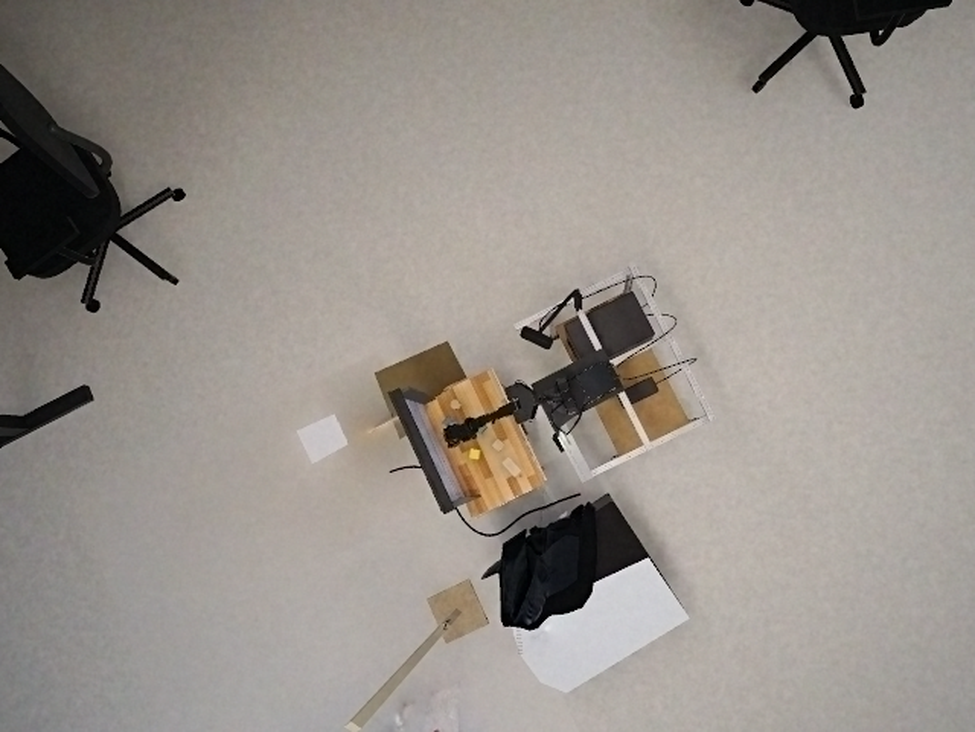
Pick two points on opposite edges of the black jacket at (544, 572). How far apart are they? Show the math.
True size ≈ 32.7 cm
Edge pixels: (499, 593), (597, 549)
Apparent size = √((597 − 499)² + (593 − 549)²) = 107 px
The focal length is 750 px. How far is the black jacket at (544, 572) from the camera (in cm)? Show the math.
Distance from the camera = focal length × true size ÷ apparent size = 750 × 32.7 ÷ 107 = 229.2 cm
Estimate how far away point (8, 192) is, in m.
2.79
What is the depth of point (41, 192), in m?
2.77
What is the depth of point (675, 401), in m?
2.68
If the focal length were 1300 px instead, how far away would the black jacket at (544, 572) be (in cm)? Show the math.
Distance from the camera = focal length × true size ÷ apparent size = 1300 × 32.7 ÷ 107 = 397.3 cm
